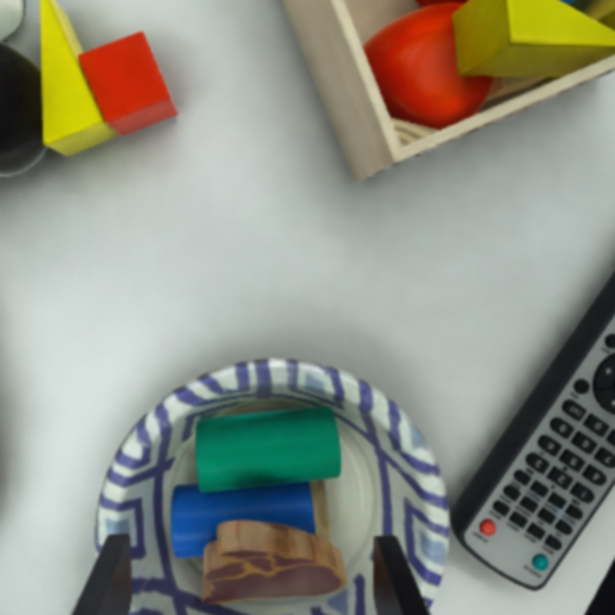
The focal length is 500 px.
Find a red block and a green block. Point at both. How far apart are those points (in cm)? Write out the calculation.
Red block: at (137, 100), depth ≈ 20.4 cm
Green block: at (285, 435), depth ≈ 20.7 cm
Gap in the image plane ≈ 15.2 cm
Depth gap = 20.7 - 20.4 = 0.3 cm
Distance = sqrt(gap in the image plane^2 + depth gap^2) = sqrt(15.2^2 + 0.3^2) = 15.2 cm
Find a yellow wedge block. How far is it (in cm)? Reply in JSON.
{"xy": [555, 41], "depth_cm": 17.4}
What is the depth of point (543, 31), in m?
0.172
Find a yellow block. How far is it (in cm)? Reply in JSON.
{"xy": [67, 95], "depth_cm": 20.3}
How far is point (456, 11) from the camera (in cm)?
19.3
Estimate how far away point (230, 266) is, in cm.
23.9
